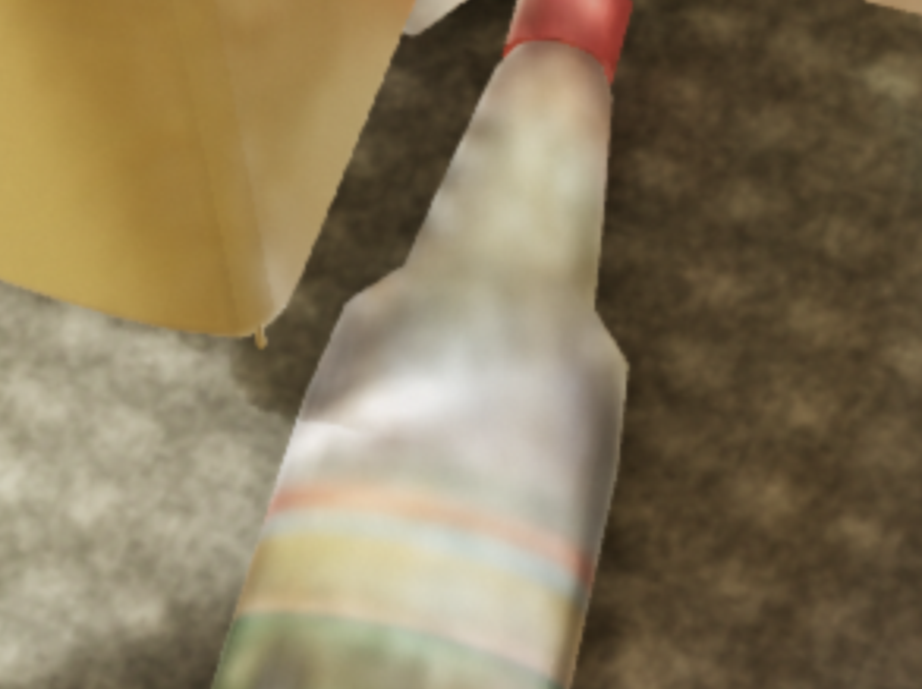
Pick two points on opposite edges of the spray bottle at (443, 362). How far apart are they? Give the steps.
Physical size ≈ 8.1 cm
Opposite edges: (333, 331), (622, 413)
Apparent size = sqrt((622 - 333)^2 + (413 - 331)^2) = 300 px
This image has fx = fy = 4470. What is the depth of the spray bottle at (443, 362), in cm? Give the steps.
Depth = focal length * physical size / apparent size = 4470 * 8.1 / 300 = 120.7 cm
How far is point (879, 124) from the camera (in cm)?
125.7
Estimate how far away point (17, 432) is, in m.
1.254
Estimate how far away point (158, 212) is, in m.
1.044
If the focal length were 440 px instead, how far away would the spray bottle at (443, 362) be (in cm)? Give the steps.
Depth = focal length * physical size / apparent size = 440 * 8.1 / 300 = 11.9 cm
